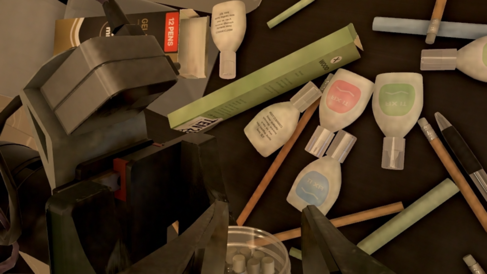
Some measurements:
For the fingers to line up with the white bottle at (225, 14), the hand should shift 0.04 m left.
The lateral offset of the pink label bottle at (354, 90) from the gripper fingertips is 0.08 m right.
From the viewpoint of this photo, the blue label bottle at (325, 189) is 0.31 m away.
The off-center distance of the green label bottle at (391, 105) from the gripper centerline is 0.10 m right.
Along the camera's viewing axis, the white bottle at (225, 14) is 0.38 m out.
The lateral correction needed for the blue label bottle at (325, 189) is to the right.
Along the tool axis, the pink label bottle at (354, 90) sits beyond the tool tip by 0.17 m.
